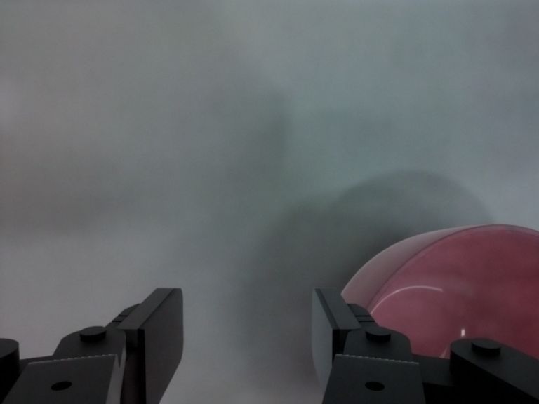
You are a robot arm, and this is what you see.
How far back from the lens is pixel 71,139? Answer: Roughly 21.7 centimetres.
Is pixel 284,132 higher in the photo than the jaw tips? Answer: Yes.
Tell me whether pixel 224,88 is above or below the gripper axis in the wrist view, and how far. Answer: Up by 9.0 centimetres.
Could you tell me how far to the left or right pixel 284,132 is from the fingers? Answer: Right by 1.5 centimetres.
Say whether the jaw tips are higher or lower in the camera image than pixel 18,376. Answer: Higher.
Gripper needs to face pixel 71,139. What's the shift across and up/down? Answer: Left by 9.3 centimetres, up by 6.1 centimetres.
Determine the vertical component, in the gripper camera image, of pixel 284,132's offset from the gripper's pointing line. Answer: Up by 6.7 centimetres.
